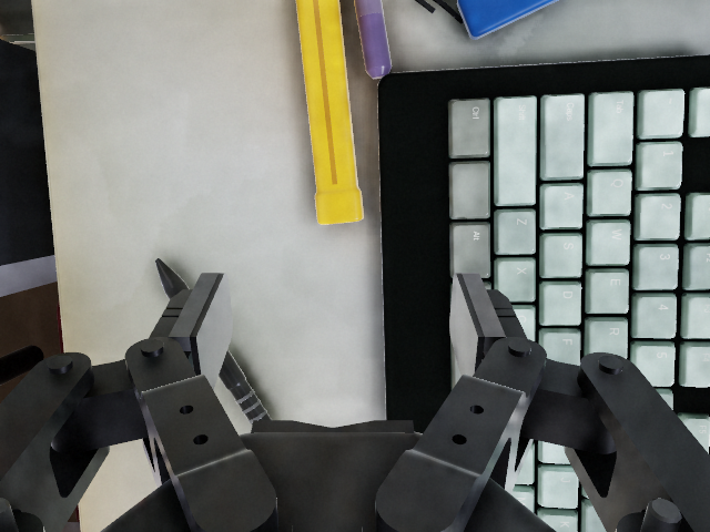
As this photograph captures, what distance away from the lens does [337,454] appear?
4.33 inches

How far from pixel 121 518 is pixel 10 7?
3.531ft

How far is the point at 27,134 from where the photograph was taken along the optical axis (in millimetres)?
374

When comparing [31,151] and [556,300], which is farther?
[31,151]

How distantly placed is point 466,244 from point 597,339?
59 mm

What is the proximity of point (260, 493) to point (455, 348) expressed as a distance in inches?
3.78

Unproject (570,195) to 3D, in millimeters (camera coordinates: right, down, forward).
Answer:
(78, -25, 222)

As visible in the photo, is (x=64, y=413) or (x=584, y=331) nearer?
(x=64, y=413)

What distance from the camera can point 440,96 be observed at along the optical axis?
227 mm

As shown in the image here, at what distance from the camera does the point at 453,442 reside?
0.104 m

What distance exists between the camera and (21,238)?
334 mm

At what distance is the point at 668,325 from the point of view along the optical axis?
0.730 ft

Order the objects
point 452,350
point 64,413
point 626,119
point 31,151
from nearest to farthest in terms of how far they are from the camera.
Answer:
1. point 64,413
2. point 626,119
3. point 452,350
4. point 31,151

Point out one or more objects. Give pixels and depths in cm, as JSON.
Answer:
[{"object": "purple pen", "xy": [371, 30], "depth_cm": 22.7}]

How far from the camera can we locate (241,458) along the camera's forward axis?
0.320ft

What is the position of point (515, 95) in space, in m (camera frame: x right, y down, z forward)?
(0.058, -0.062, 0.223)

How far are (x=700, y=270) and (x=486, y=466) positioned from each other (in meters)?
0.159

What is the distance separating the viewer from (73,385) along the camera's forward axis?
127 millimetres
